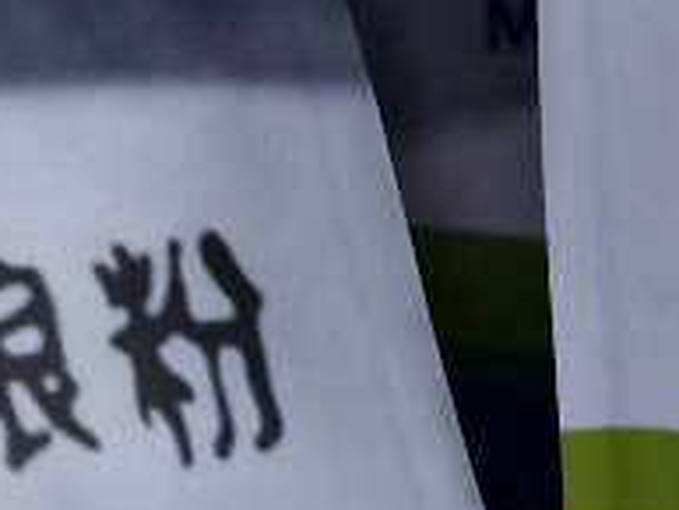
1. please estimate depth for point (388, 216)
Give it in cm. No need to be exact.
105
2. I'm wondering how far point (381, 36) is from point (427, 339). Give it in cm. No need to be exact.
4
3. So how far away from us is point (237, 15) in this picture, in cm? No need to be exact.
105
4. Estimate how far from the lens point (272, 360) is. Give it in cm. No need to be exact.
103
